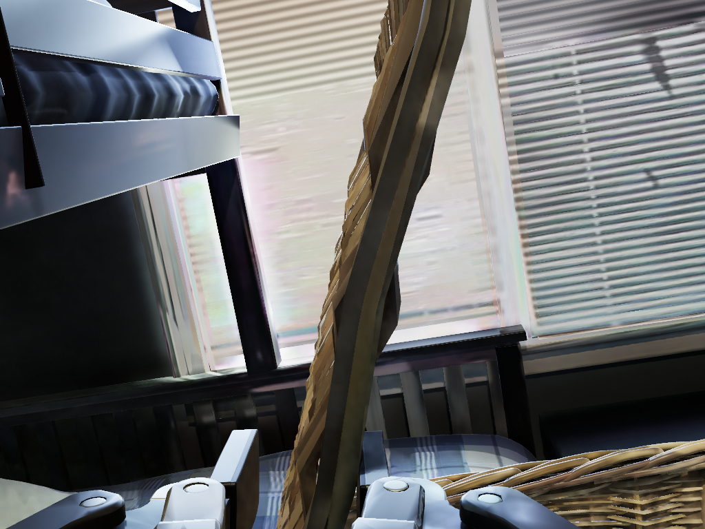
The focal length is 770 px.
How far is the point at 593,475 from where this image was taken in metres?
0.549

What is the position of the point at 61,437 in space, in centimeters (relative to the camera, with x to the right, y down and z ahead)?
(-74.5, 44.2, 197.8)

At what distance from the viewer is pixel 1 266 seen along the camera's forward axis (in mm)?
1892

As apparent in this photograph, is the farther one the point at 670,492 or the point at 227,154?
the point at 227,154

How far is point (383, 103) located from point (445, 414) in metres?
1.796

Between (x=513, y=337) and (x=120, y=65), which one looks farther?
(x=513, y=337)

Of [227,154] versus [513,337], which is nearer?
[227,154]

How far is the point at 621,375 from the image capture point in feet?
6.072

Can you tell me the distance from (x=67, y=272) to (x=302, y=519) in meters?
1.810

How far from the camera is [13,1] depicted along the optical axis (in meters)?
0.796

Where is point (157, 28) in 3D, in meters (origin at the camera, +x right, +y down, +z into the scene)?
(-0.322, -0.389, 1.275)

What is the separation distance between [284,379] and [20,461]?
708 millimetres

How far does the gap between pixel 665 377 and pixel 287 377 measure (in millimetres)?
901

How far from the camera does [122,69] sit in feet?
3.745

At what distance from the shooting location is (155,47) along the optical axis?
1.247 metres

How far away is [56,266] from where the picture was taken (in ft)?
6.178

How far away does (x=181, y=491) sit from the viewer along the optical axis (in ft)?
0.515
